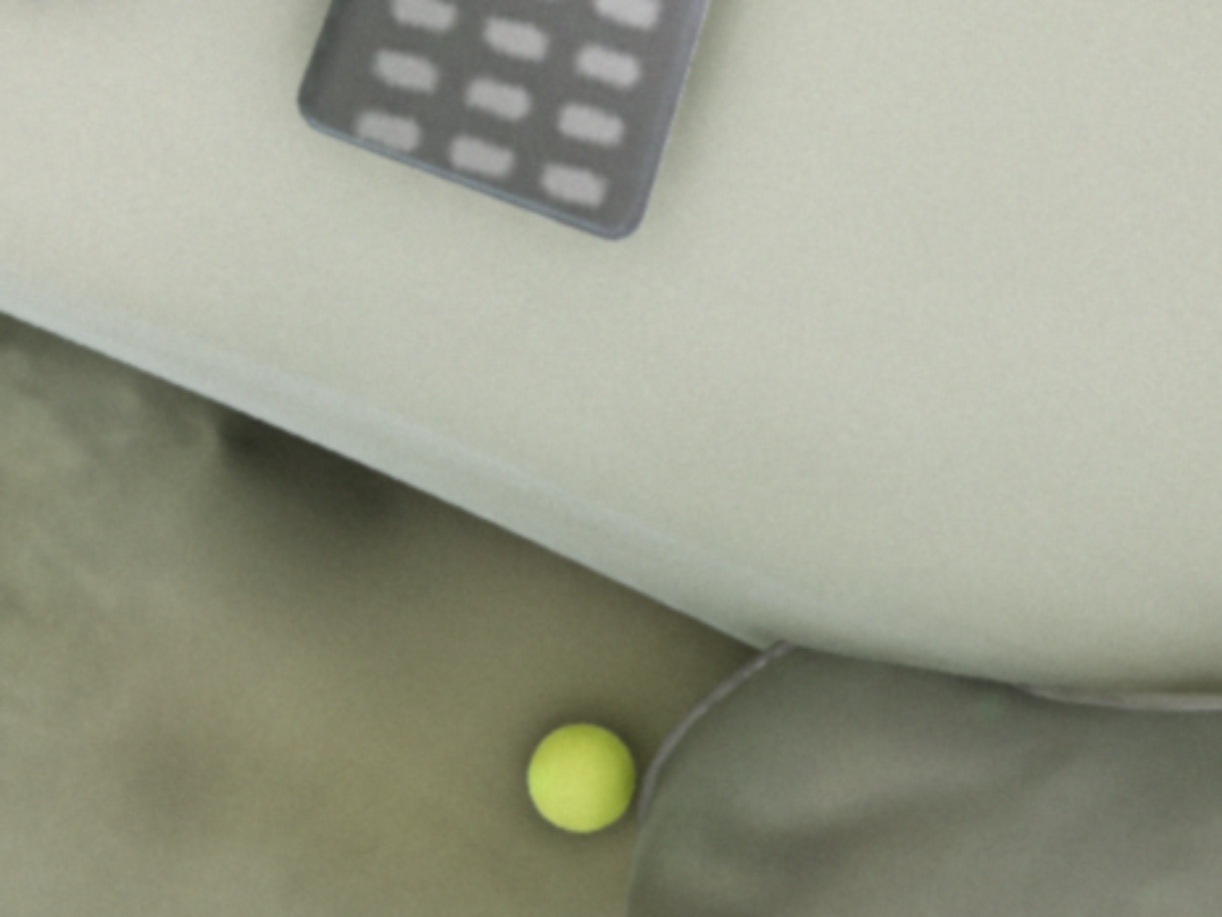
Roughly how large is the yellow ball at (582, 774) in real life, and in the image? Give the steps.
True size ≈ 3.0 cm
Edges: (582, 724), (582, 829)
Size in the image = 829 − 724 = 105 px
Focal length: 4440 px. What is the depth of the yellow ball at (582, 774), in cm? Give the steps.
Distance from the camera = focal length × true size / size in the image = 4440 × 3.0 / 105 = 126.9 cm
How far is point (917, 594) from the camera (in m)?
1.10
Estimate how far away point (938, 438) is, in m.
1.05
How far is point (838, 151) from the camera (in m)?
1.02
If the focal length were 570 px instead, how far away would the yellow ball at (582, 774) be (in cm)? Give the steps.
Distance from the camera = focal length × true size / size in the image = 570 × 3.0 / 105 = 16.3 cm
